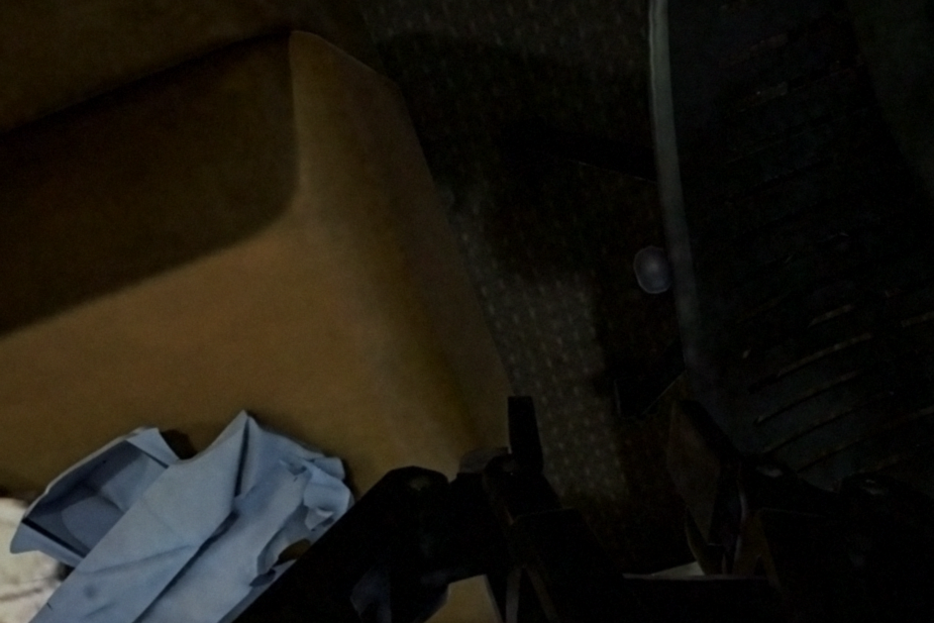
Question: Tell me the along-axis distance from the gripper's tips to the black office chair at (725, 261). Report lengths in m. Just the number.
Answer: 0.217

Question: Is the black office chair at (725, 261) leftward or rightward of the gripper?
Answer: right

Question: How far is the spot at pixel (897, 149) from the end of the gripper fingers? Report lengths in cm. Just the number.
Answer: 33.5

